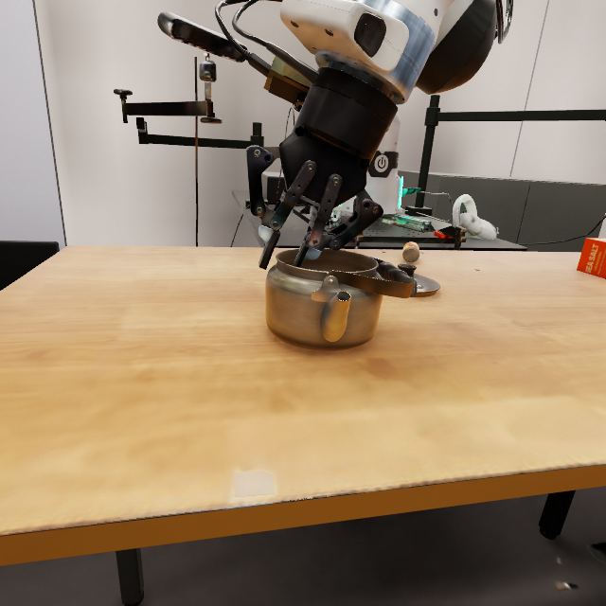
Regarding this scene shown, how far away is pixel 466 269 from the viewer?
2.301 feet

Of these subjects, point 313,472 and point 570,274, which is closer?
point 313,472

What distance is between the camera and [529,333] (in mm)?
444

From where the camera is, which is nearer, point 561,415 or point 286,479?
point 286,479

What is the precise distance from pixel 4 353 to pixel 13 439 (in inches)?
4.95

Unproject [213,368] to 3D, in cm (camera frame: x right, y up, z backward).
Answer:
(-7.2, -5.3, -33.2)

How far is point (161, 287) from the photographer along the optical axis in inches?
20.31

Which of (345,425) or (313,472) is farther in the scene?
(345,425)

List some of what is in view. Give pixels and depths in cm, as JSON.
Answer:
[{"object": "white electronic gadget", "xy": [485, 229], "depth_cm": 100.0}, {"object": "silver pot", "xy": [352, 293], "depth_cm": 35.0}]

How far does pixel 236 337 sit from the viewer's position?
39.0 centimetres

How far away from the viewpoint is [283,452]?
24.4 cm

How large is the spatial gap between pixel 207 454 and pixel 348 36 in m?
0.278

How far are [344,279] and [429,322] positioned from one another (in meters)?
0.158

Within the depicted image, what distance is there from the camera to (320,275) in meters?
0.350

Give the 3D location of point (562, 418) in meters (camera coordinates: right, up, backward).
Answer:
(0.184, -0.082, -0.294)

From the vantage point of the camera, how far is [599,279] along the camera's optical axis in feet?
2.259

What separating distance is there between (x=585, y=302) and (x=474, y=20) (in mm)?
387

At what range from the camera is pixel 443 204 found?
1835 millimetres
